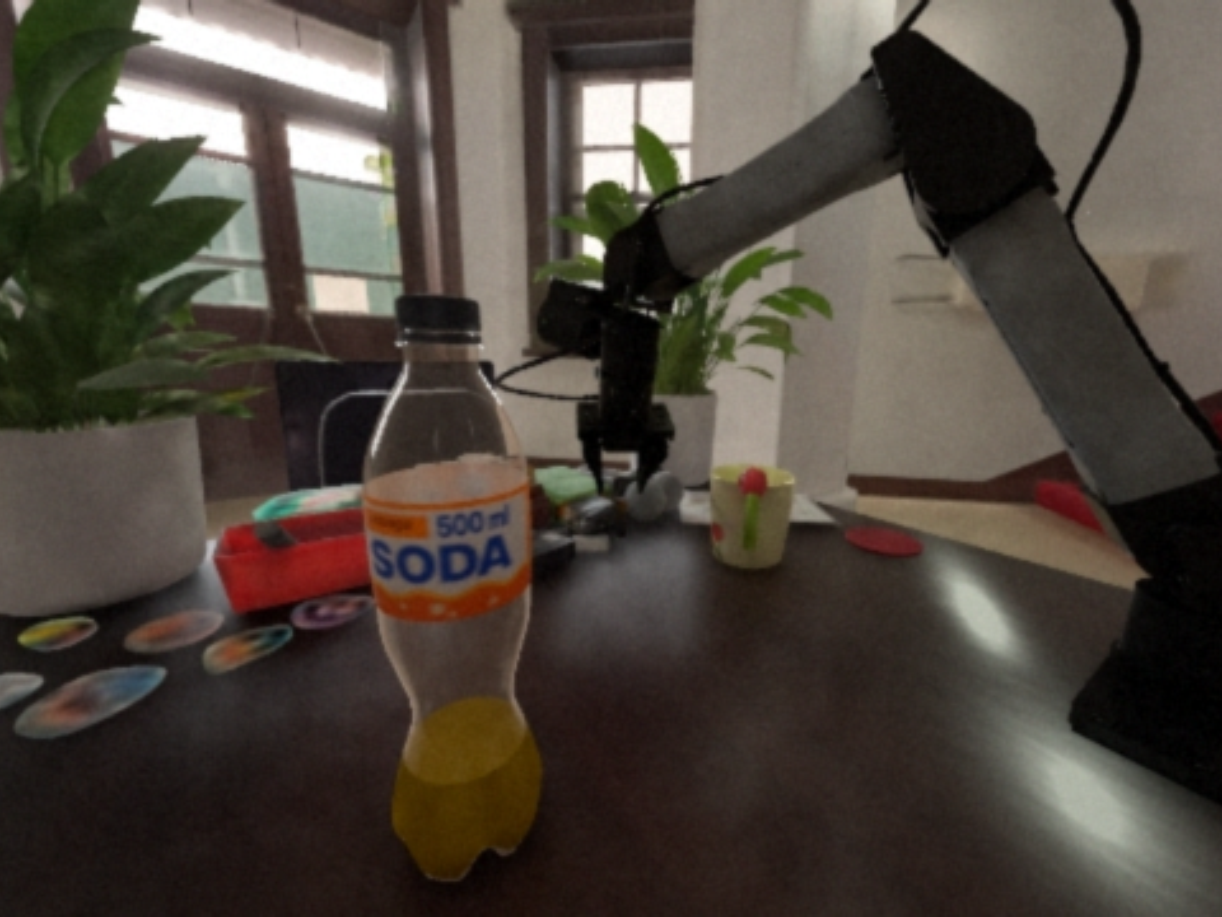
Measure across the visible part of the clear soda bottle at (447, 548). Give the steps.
Physical span ≈ 21.7 cm
Edge pixels: (438, 329), (463, 878)
Apparent span = √((463 - 438)² + (878 - 329)²) = 550 px
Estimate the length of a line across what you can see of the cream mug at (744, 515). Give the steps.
Physical span ≈ 8.1 cm
Edge pixels: (710, 515), (789, 515)
Apparent span = 789 - 710 = 79 px
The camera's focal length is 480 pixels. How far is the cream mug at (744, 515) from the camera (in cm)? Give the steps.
Distance = focal length · physical span / apparent span = 480 · 8.1 / 79 = 49.2 cm
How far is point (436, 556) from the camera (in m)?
0.168
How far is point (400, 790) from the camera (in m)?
0.202
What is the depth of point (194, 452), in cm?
45.9
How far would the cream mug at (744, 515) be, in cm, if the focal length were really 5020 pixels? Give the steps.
Distance = focal length · physical span / apparent span = 5020 · 8.1 / 79 = 514.7 cm
